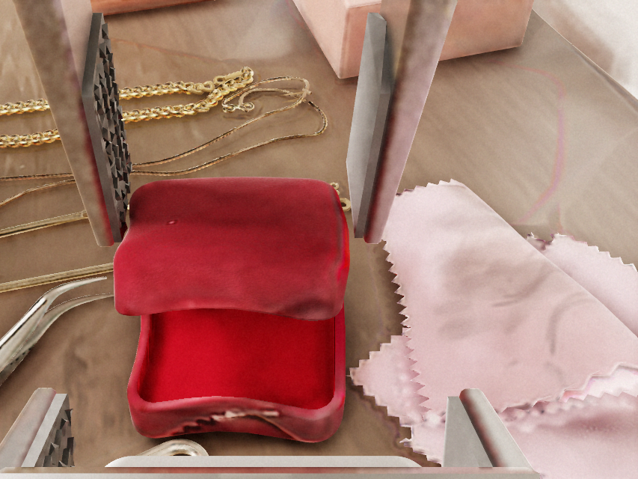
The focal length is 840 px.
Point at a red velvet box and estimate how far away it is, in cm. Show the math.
Location: (253, 349)
Opposite edges: (227, 431), (233, 176)
Apparent span = √((233 − 227)² + (431 − 176)²) = 255 px
Real span ≈ 6.3 cm
Depth = focal length × real span / apparent span = 840 × 6.3 / 255 = 20.8 cm
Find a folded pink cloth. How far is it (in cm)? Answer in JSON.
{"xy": [511, 322], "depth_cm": 21.8}
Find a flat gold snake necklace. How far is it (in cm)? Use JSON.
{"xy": [78, 275], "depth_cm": 23.9}
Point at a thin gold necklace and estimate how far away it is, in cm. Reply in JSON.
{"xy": [297, 101], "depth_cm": 28.6}
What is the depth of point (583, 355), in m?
0.208
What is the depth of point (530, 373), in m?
0.207
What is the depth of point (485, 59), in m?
0.312
